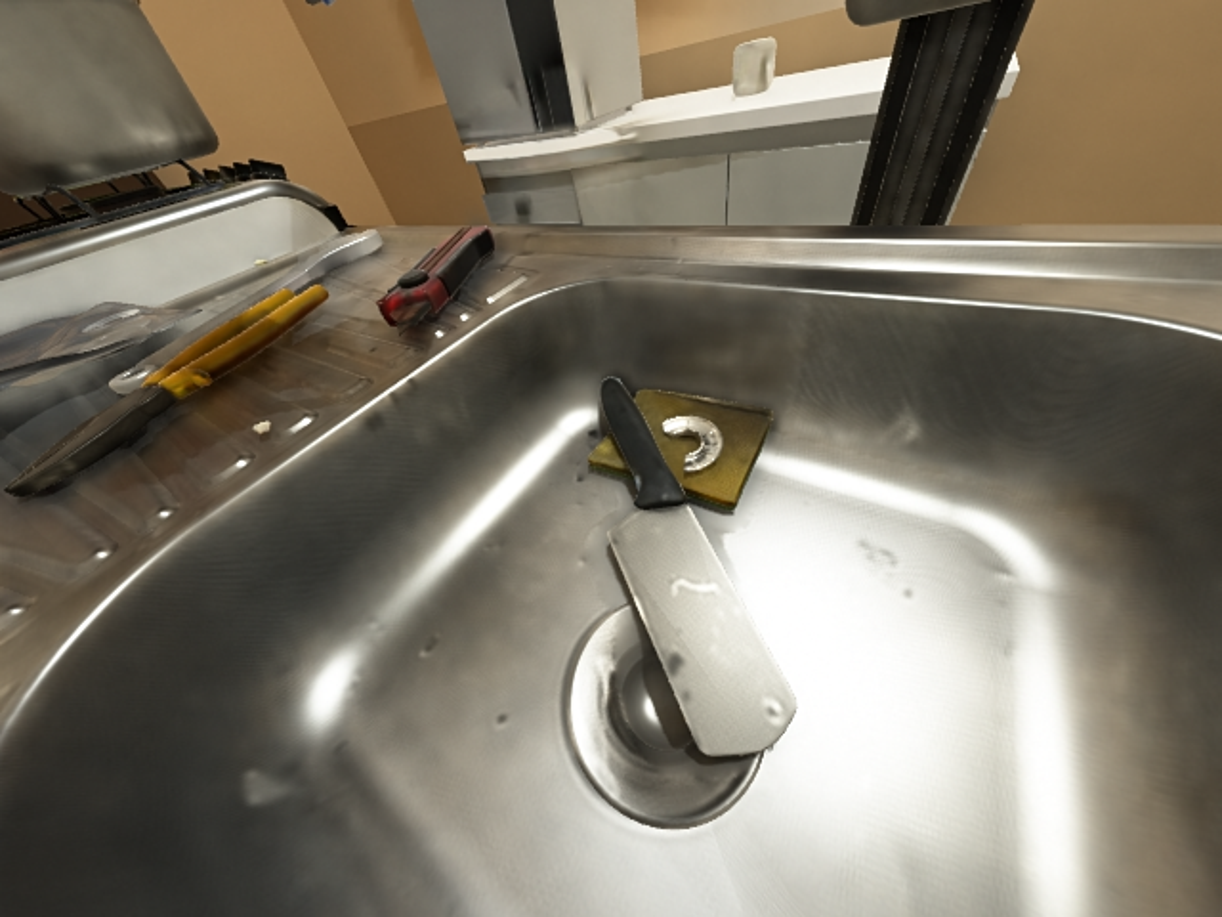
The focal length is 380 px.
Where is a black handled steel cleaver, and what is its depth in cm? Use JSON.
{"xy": [755, 705], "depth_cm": 17.0}
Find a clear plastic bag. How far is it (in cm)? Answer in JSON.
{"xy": [92, 331], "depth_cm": 29.3}
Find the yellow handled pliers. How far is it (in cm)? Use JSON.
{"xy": [132, 417], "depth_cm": 22.6}
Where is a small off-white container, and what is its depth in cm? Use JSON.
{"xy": [745, 73], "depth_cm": 80.5}
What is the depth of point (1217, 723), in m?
0.126
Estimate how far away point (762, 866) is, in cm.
14.1
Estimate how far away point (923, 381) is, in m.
0.212
